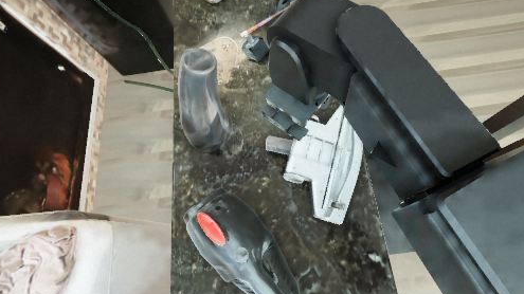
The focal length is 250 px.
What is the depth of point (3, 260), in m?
0.572
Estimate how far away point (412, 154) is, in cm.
17.1
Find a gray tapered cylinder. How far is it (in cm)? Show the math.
Pixel: (198, 124)
Edge pixels: (178, 105), (219, 95)
Size in pixels = sqrt((219 - 178)**2 + (105 - 95)**2) = 42 px
Actual size ~ 7.2 cm
Depth = focal length * actual size / size in pixels = 250 * 7.2 / 42 = 42.9 cm
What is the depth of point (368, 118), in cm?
20.1
